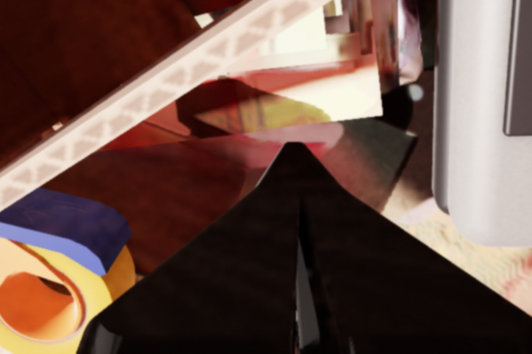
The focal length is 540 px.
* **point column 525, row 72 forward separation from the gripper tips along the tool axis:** 31.0 centimetres
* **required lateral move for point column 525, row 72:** right
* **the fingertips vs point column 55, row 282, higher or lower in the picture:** higher
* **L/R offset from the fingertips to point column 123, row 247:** left 14.4 centimetres
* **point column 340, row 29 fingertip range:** 39.9 centimetres
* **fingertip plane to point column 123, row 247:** 24.2 centimetres
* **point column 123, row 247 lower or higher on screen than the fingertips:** lower
